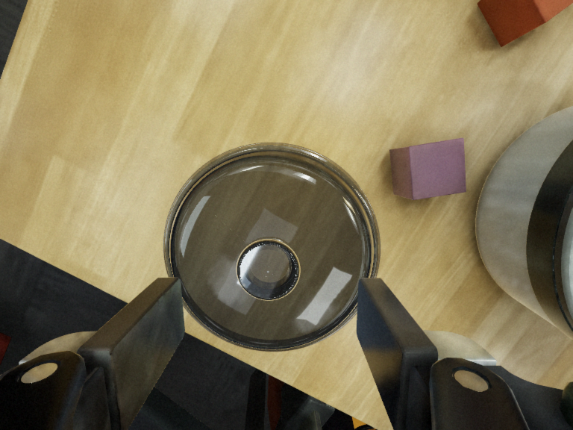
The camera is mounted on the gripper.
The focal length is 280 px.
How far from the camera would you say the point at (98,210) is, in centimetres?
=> 16.2 centimetres.
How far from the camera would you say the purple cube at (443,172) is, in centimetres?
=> 12.9 centimetres.
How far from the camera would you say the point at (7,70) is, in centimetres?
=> 14.9 centimetres.
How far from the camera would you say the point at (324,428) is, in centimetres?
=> 35.8 centimetres.
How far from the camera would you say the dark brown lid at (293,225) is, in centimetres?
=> 14.1 centimetres.
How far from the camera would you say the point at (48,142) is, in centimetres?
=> 15.5 centimetres.
